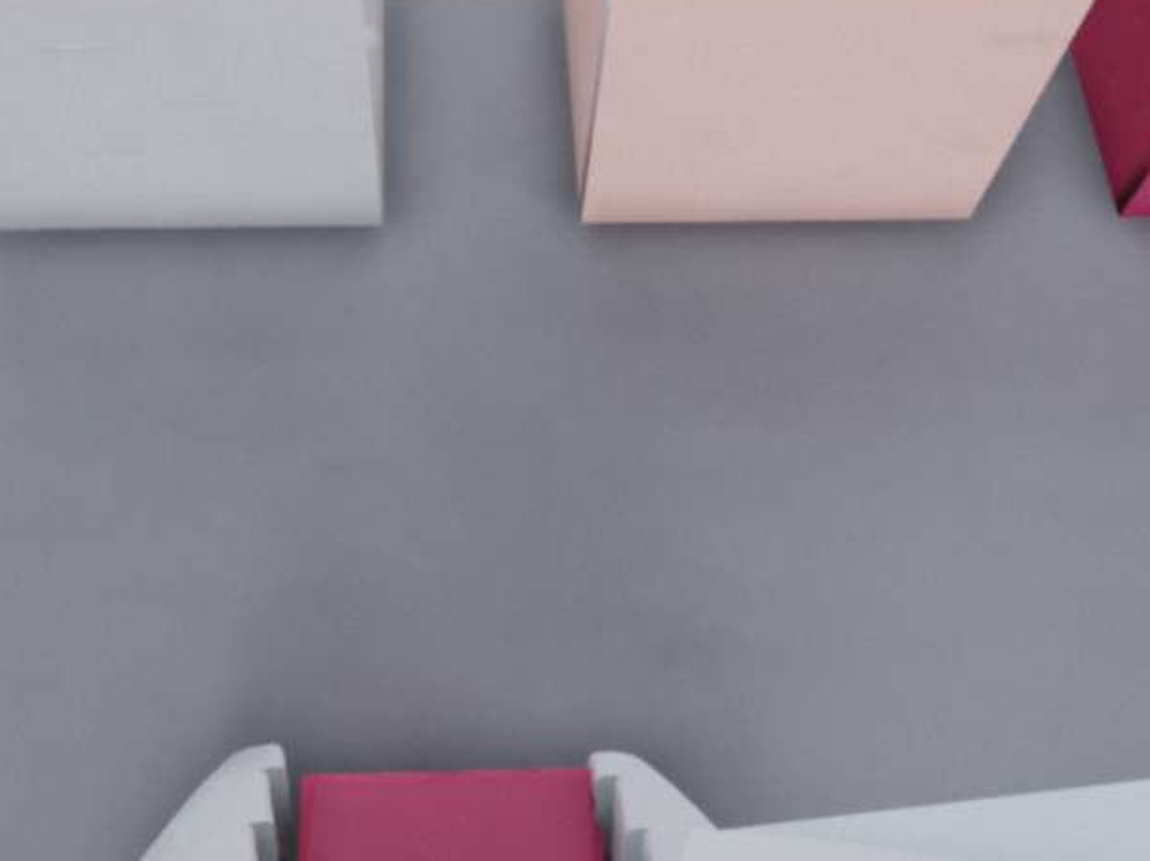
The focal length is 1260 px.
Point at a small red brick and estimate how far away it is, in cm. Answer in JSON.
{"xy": [377, 835], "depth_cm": 13.2}
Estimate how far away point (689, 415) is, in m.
0.183
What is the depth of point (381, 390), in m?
0.185
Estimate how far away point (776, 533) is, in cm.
17.5
